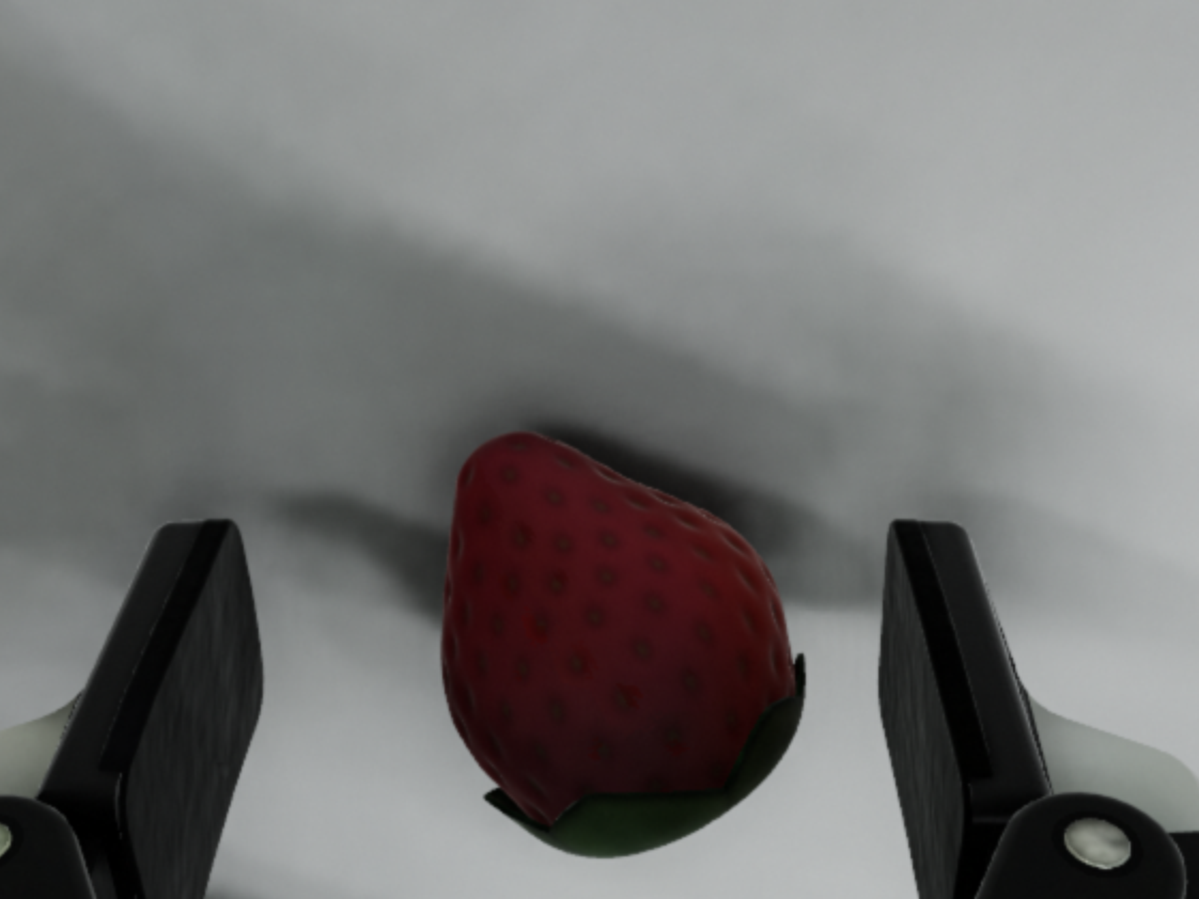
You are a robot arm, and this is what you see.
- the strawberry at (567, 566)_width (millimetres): 33
